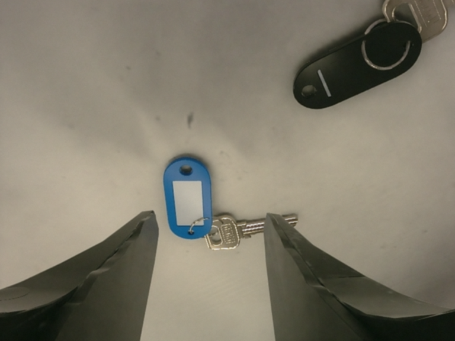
Lateral shift needed to align the end effector with the point at (442, 205)? Report lengths in centimeters. A rough figure will do. Don't use digits.
=> Right by twelve centimetres
Please report the left/right offset of the point at (439, 189) from the gripper. Report lengths in centimeters. A rough figure will do. Don't use digits.
=> Right by eleven centimetres
In the left-right direction, how far is the point at (22, 234) from the fingers? Report lengths in centimeters. A rough figure will do. Don't use digits.
=> Left by ten centimetres
If the hand keeps moving straight where it points, how far until the fingertips are level with the point at (22, 234)? Report lengths in centimeters. A rough figure will do. Don't use digits.
=> Two centimetres
What is the forward (approach-axis) distance from the jaw tips to the point at (439, 189)? Report lengths in centimeters. A rough figure will do. Don't use digits.
=> Three centimetres
